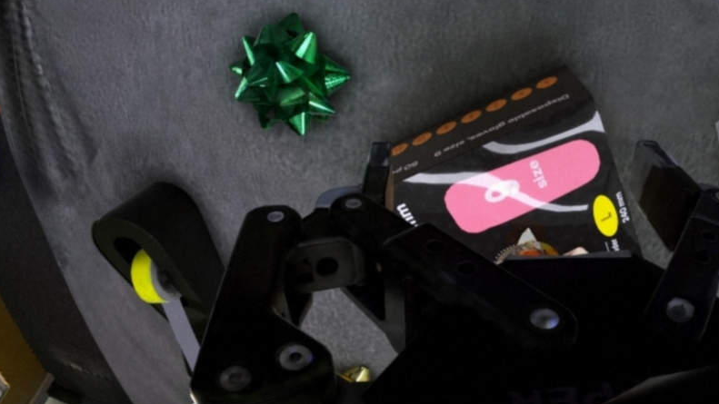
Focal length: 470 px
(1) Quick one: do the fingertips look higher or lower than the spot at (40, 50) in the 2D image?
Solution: The fingertips are lower in the 2D image.
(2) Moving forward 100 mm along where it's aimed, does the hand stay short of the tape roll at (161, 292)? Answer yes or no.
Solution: No.
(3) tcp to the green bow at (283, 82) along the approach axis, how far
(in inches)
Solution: The green bow at (283, 82) is 3.4 in ahead.
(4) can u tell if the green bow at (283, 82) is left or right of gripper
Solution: For the green bow at (283, 82), it's left.
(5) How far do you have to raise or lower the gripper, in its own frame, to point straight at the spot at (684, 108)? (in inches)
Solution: The gripper's vertical error to the spot at (684, 108), expressed in its own frame, is 0.9 in down.
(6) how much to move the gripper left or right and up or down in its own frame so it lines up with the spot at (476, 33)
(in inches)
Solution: It's 0.1 in to the left and 0.8 in up in the gripper's frame.
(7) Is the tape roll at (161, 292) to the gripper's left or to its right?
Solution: Looks like left.
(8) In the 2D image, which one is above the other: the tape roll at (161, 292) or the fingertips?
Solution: The fingertips appear above the tape roll at (161, 292) in the 2D image.
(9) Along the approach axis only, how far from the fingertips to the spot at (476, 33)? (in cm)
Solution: Still 11.6 cm.
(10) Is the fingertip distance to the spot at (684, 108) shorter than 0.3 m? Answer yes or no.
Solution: Yes.
